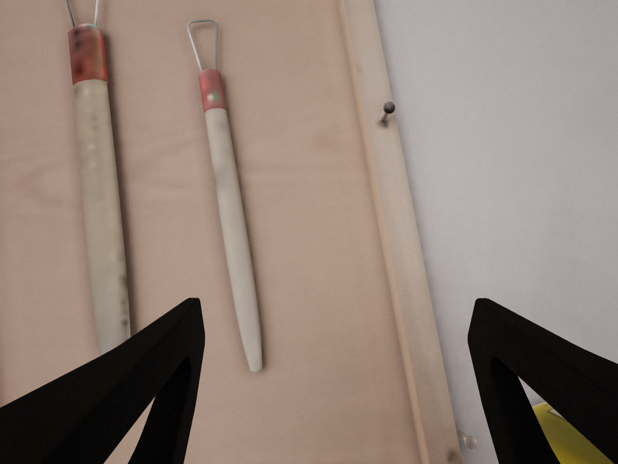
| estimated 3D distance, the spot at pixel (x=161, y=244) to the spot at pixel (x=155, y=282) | 1.0 inches |
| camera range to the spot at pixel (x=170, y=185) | 11.9 inches |
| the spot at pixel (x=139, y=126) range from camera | 12.0 inches |
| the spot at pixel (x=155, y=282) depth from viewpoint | 11.6 inches |
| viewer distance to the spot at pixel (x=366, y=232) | 12.1 inches |
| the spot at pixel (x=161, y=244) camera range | 11.7 inches |
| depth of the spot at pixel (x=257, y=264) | 11.8 inches |
